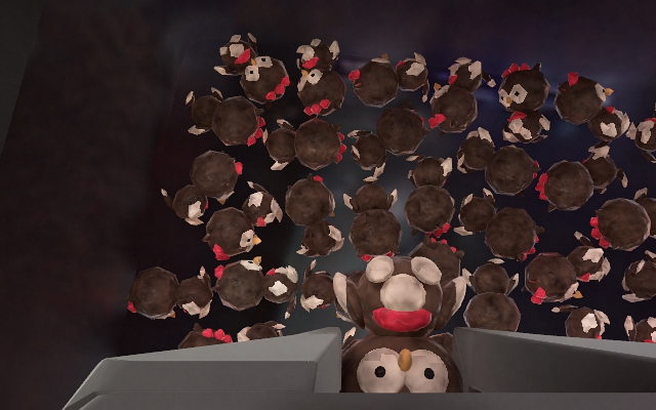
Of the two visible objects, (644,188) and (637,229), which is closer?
(637,229)

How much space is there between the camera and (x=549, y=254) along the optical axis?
0.272 meters

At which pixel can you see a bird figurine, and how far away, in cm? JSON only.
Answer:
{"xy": [592, 322], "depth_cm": 25.7}

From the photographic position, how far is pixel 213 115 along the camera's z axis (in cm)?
28.5

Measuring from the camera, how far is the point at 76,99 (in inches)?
8.69

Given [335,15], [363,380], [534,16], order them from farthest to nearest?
[335,15]
[534,16]
[363,380]

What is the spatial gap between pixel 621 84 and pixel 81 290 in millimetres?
263

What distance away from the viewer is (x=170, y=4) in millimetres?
284

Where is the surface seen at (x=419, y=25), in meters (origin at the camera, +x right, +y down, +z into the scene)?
(0.042, -0.081, 0.281)

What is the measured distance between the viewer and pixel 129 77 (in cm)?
25.9

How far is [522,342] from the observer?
3.27 inches

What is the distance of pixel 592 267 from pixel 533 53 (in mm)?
101

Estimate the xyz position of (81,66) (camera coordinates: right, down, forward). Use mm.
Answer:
(-88, -50, 221)

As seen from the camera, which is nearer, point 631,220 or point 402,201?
point 631,220

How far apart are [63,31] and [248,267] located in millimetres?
118

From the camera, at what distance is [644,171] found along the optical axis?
0.297 meters

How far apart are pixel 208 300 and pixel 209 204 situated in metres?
0.048

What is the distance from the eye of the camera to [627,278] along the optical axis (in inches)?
10.80
